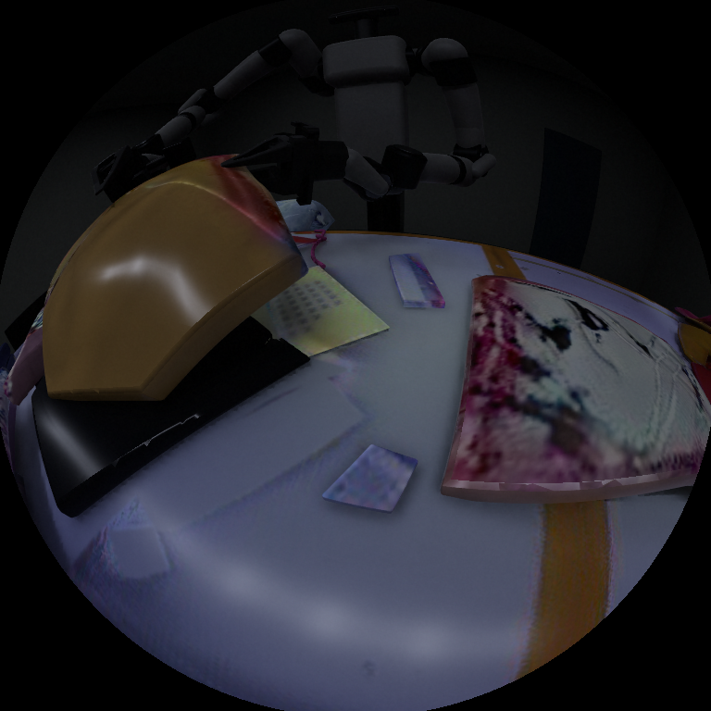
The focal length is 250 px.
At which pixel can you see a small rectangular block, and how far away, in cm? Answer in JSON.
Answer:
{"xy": [366, 480], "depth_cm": 10.8}

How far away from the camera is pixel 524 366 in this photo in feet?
0.453

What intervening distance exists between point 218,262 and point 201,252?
0.056 feet

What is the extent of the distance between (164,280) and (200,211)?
5.8cm

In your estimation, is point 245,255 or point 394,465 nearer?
point 394,465

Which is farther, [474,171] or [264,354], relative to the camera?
[474,171]

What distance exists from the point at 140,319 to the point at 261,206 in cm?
11.5

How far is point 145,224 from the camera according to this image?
12.9 centimetres

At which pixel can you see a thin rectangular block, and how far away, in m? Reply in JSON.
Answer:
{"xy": [409, 280], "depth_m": 0.269}

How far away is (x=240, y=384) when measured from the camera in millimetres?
155

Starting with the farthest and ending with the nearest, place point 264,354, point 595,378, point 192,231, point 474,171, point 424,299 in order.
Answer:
point 474,171 → point 424,299 → point 264,354 → point 192,231 → point 595,378

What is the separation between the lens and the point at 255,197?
15.4 centimetres

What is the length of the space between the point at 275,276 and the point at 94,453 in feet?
0.592

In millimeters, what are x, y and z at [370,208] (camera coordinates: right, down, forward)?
(45, -432, 648)

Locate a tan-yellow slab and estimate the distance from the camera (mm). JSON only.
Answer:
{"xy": [155, 243], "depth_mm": 125}

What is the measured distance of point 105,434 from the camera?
107mm

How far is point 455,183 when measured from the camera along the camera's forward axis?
1.261ft

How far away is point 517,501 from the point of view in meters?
0.088

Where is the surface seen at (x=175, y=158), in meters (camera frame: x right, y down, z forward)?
(-0.257, -0.281, 0.209)

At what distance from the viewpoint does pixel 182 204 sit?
0.134m
